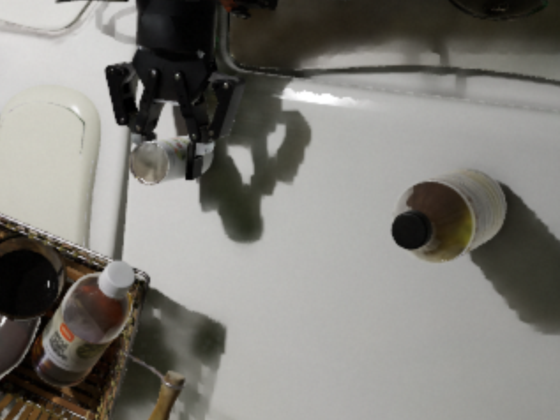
the white salt canister at (170,163) distance to camera: 1.2 meters
the surface at (278,159) z distance from camera: 1.3 meters
depth to the surface at (128,15): 1.3 meters
distance camera to the surface at (357,101): 1.2 meters
Distance (the surface at (128,15), the surface at (495,313)): 0.5 meters
depth at the surface at (488,45): 1.2 meters
real distance the white salt canister at (170,163) to the surface at (271,279): 0.2 meters
the surface at (495,313) camera distance: 1.2 meters
